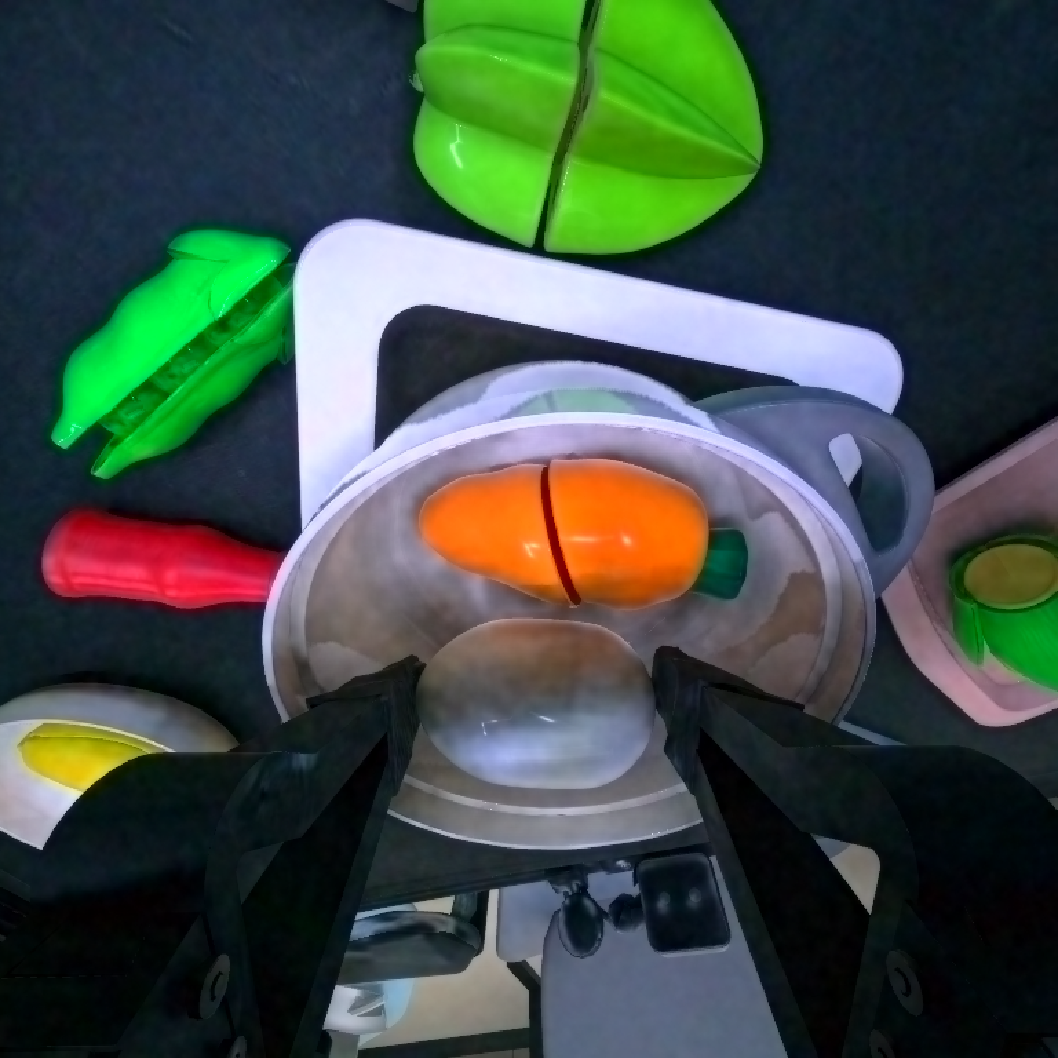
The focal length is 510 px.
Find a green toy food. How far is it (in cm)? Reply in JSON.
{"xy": [484, 163], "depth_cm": 10.5}
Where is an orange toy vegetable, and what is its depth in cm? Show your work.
Position in the image: (627, 533)
Endpoints: (645, 468), (652, 604)
Span in the image = sqrt((652 - 645)^2 + (604 - 468)^2) = 136 px
Real span ≈ 3.2 cm
Distance from the camera = focal length * real span / span in the image = 510 * 3.2 / 136 = 12.0 cm
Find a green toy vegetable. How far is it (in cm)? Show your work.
Position in the image: (116, 357)
Endpoints: (126, 294), (178, 351)
Span in the image = sqrt((178 - 126)^2 + (351 - 294)^2) = 77 px
Real span ≈ 2.0 cm
Distance from the camera = focal length * real span / span in the image = 510 * 2.0 / 77 = 13.2 cm
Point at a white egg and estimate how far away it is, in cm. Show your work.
Position in the image: (547, 703)
Endpoints: (416, 703), (655, 703)
Span in the image = 655 - 416 = 239 px
Real span ≈ 5.3 cm
Distance from the camera = focal length * real span / span in the image = 510 * 5.3 / 239 = 11.3 cm
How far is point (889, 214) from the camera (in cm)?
14.1
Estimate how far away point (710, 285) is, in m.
0.149
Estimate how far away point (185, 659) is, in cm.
22.6
